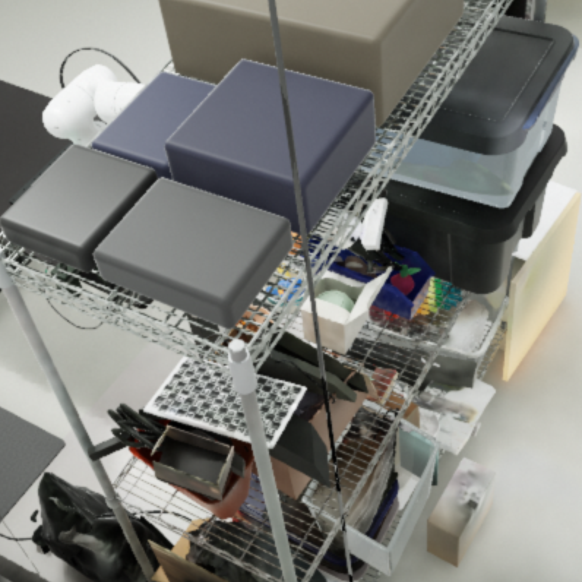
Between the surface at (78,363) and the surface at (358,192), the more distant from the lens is the surface at (78,363).
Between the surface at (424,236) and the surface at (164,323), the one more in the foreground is the surface at (164,323).
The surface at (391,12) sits 162 centimeters from the camera.
